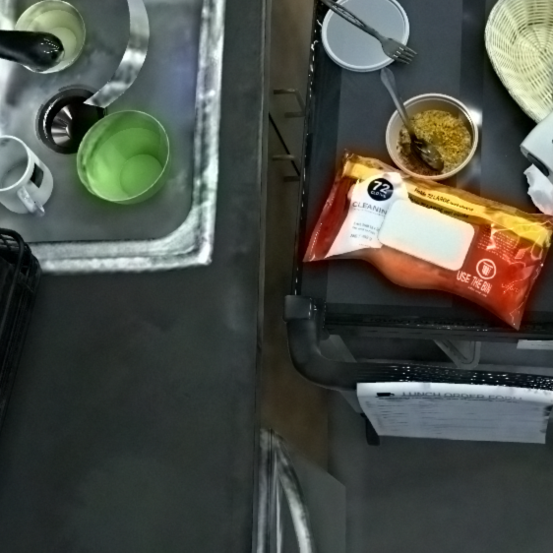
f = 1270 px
Depth of the spot at (411, 520) from the viewer, in feet? Digits only.
7.7
I want to know how far the paper sheet at (392, 416) is from the spot at (12, 295). Use feet. Digits only.
1.6
the paper sheet at (392, 416) vs the spot at (344, 464), which is further away
spot at (344, 464)
The spot at (399, 439) or the spot at (12, 295): which one is nearer the camera?
spot at (12, 295)
Guess how far the plastic tub at (466, 119) is from the lens. Use feet. Digits only.
5.3
How far away from the viewer does the spot at (136, 311) sit, in feet? Digits only.
5.3
